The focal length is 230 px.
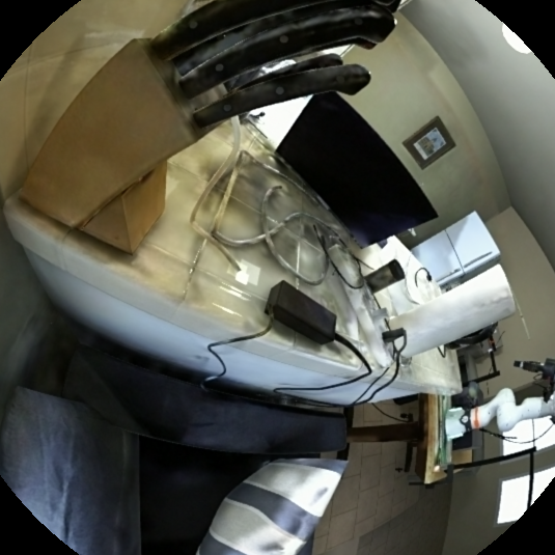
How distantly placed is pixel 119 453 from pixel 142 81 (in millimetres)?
592

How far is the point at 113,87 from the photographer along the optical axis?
82mm

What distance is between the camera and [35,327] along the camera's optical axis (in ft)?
0.99

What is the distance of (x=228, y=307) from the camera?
10.43 inches

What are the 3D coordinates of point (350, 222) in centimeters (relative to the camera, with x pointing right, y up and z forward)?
(17.4, 13.2, 53.3)

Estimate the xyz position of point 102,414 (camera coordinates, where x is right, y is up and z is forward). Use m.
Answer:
(-0.364, -0.284, 0.332)

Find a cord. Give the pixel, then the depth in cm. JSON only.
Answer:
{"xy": [268, 167], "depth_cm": 46.5}

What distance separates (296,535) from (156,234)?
570 mm

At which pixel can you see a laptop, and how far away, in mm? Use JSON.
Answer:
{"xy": [343, 178], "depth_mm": 453}

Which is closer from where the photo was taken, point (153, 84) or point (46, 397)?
point (153, 84)

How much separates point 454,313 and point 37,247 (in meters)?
0.67

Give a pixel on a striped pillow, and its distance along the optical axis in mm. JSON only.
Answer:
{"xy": [257, 542], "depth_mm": 236}

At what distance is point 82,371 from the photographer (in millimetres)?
346

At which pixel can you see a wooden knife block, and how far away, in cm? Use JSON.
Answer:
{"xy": [144, 102], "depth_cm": 9.4}

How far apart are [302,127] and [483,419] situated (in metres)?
1.39

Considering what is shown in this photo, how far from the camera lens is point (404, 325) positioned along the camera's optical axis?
447 mm

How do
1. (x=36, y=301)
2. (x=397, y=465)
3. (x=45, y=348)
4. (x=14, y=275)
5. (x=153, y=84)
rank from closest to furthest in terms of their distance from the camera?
(x=153, y=84), (x=14, y=275), (x=36, y=301), (x=45, y=348), (x=397, y=465)

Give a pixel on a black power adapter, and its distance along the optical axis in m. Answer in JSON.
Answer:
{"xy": [302, 317], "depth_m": 0.293}

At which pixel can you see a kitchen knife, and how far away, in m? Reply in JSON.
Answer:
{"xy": [184, 34], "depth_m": 0.068}

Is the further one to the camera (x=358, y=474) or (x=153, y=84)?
(x=358, y=474)

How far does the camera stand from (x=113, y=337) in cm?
46.2

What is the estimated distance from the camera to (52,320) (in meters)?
0.39

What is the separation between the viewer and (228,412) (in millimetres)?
501
